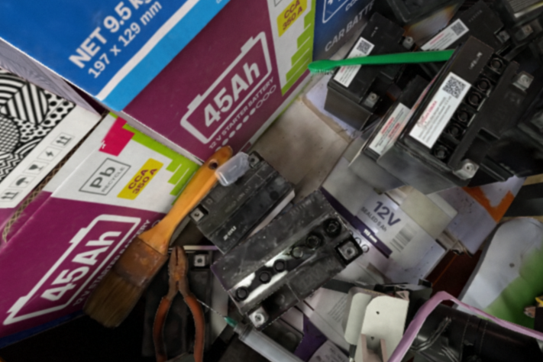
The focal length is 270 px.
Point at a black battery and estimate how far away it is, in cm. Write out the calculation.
Pixel: (269, 254)
Edges: (232, 300), (342, 221)
Apparent size = √((342 − 232)² + (300 − 221)²) = 135 px
True size ≈ 11.3 cm
Depth = focal length × true size ÷ apparent size = 270 × 11.3 ÷ 135 = 22.6 cm
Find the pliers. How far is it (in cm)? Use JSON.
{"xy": [179, 269], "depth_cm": 29.1}
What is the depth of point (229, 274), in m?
0.217
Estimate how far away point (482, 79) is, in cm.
22.6
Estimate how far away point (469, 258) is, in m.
0.597
